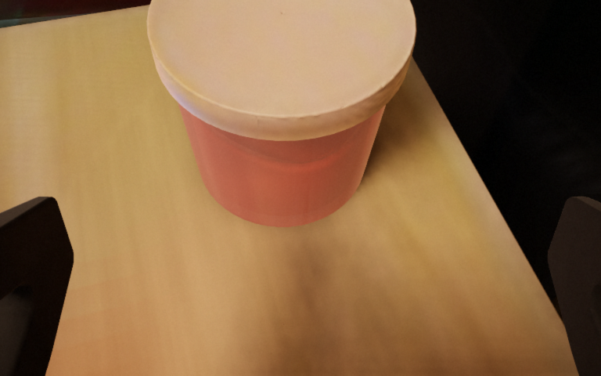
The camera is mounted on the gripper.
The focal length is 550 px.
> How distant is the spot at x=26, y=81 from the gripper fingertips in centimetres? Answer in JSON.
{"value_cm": 17.1}
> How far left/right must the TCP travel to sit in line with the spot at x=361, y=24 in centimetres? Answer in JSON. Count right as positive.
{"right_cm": 1.4}
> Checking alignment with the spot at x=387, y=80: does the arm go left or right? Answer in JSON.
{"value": "right"}
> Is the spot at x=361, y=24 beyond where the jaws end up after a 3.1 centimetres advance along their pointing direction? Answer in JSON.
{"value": true}
